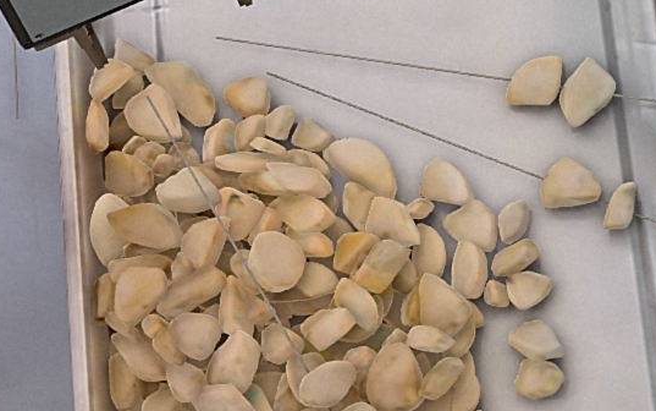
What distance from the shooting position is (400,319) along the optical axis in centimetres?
141.8

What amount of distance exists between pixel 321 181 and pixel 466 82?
113 millimetres

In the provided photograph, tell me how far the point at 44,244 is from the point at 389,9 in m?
0.256

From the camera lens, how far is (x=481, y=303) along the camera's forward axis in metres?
1.430

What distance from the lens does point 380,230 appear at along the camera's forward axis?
1418 mm

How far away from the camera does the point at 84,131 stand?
1444mm

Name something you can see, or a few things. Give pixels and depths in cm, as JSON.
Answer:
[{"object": "skewer", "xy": [325, 383], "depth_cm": 136.3}, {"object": "beige flattened chunk", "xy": [221, 407], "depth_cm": 136.9}]

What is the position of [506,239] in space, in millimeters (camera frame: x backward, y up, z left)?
(-1429, -20, -107)

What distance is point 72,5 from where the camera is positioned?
1130 mm

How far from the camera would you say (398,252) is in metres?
1.403

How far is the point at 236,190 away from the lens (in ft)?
4.677

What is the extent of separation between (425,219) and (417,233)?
0.110 feet

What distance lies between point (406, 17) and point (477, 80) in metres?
0.060

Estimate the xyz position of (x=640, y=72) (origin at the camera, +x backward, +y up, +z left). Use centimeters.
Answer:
(-146.6, 8.1, -19.2)

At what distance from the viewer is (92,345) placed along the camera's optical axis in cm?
139.9
